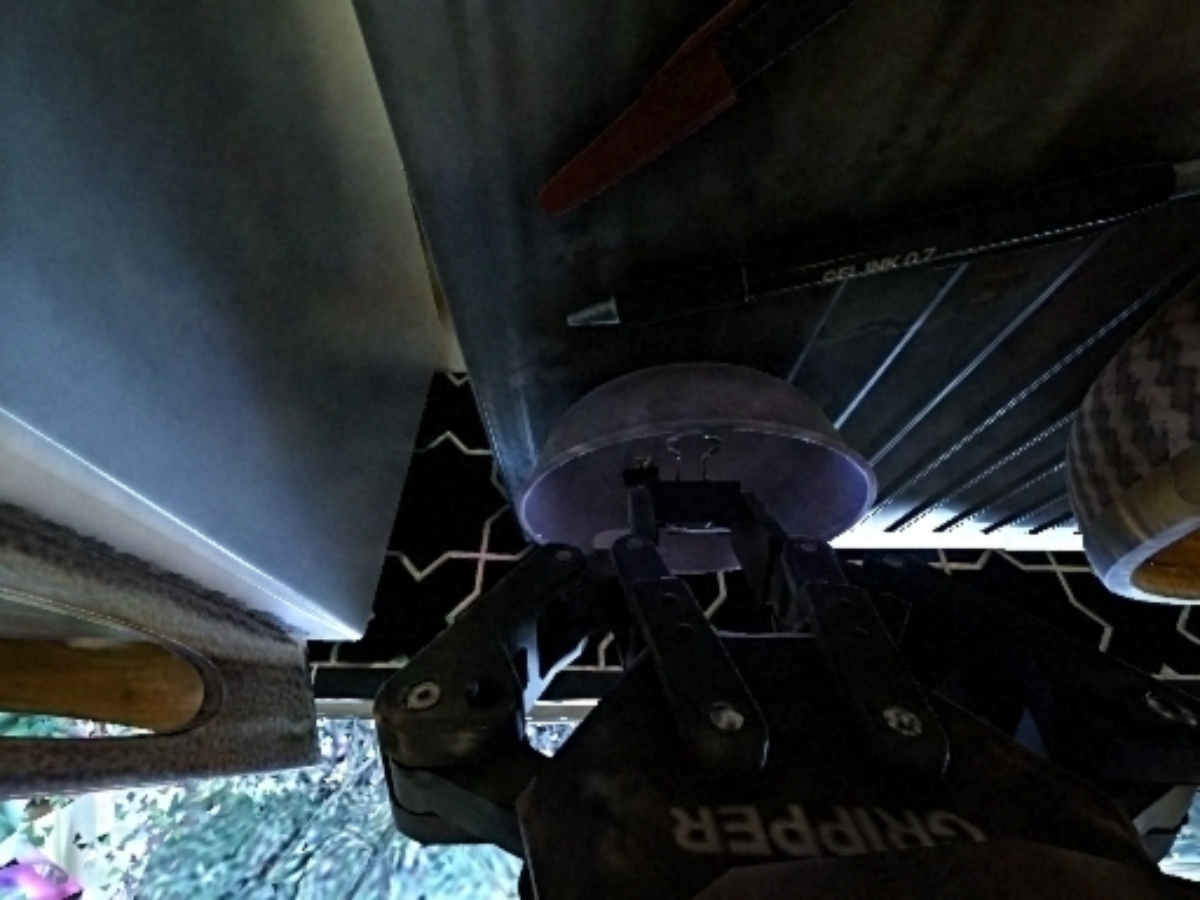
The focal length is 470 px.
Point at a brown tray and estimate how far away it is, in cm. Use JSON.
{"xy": [153, 631], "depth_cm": 17.3}
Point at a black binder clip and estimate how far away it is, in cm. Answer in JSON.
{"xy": [690, 500], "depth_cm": 16.0}
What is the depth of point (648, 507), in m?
0.15
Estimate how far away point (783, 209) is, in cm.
11.1
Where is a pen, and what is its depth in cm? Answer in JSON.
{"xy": [926, 235], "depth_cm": 10.7}
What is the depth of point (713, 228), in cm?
11.5
